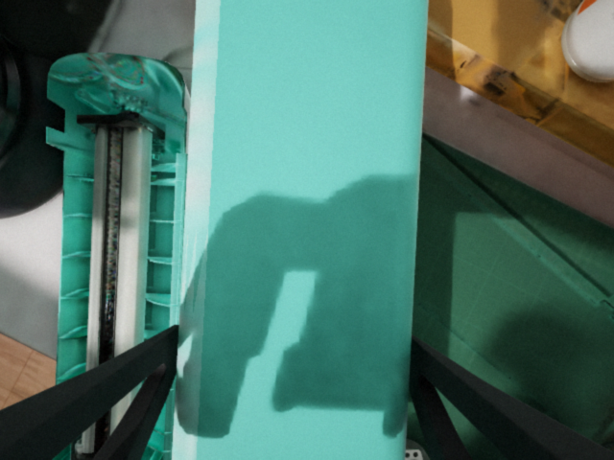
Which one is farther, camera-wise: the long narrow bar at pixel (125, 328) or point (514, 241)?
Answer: Point (514, 241), I'd say.
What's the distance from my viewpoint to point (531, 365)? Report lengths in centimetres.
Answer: 22.5 centimeters or so.
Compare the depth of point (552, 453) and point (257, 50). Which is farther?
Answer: Probably point (257, 50).
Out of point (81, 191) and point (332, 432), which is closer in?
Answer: Point (332, 432), I think.
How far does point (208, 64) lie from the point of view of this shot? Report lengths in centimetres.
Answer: 8.6 centimeters from the camera.
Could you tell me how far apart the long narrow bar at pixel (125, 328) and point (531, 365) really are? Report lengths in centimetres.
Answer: ~35.6 centimeters
